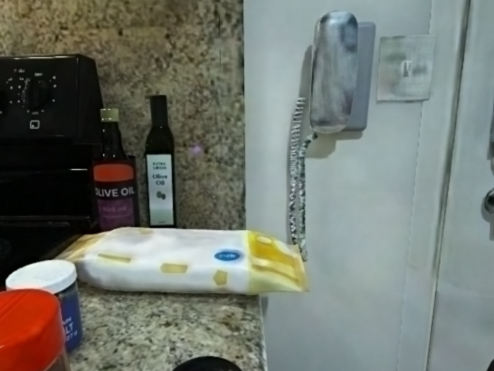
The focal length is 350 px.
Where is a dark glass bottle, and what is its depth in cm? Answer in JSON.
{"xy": [162, 205], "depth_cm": 62.6}
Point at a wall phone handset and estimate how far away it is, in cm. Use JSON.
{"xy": [346, 63], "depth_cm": 57.1}
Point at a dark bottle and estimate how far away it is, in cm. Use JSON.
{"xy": [114, 163], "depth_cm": 57.1}
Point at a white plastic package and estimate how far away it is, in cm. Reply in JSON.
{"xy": [234, 251], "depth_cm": 47.7}
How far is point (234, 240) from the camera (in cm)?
51.3
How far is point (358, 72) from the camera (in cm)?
61.9
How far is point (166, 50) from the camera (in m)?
0.639
